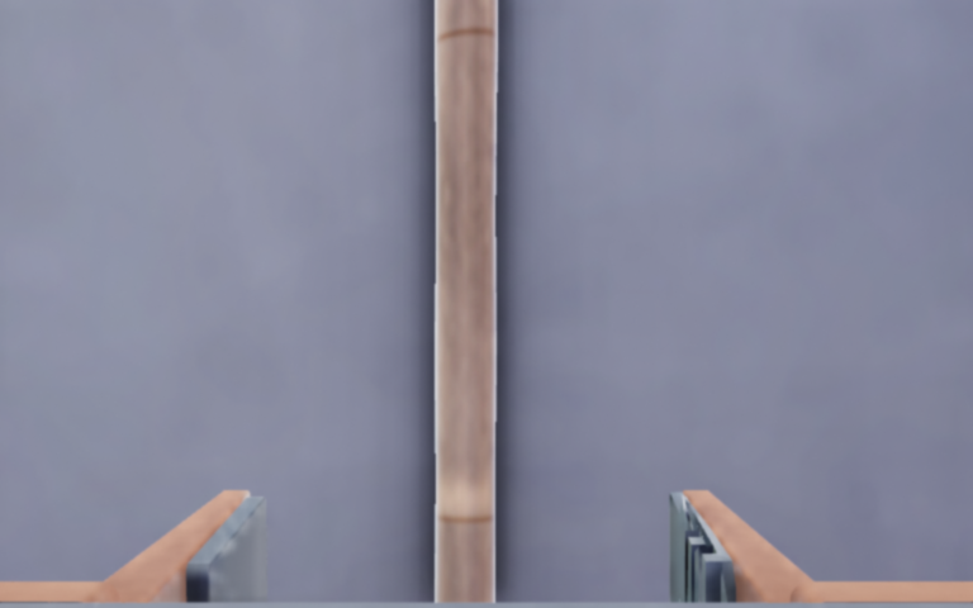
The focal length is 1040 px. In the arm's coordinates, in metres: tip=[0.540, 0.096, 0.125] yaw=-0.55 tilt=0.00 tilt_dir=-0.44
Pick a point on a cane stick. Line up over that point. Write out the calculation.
Cane stick: at (474, 455)
Spot straight below the gripper: (475, 402)
Offset right in the image ≈ 0.000 m
Offset up in the image ≈ -0.017 m
Image right, in the arm's axes = (cos(yaw), sin(yaw)) = (cos(-0.55), sin(-0.55)) = (0.853, -0.523)
Image up, in the arm's axes = (-sin(yaw), cos(yaw)) = (0.523, 0.853)
Move = offset right · image right + offset up · image up = 0.000 · (0.853, -0.523) + (-0.017) · (0.523, 0.853) = (-0.009, -0.015) m
Goal = tip + move = (0.540, 0.096) + (-0.009, -0.015) = (0.531, 0.081) m
Distance to move = √((-0.009)² + (-0.015)²) = 0.017 m
Lined up before the move (within 0.02 m)? 0.017 < 0.02, so yes
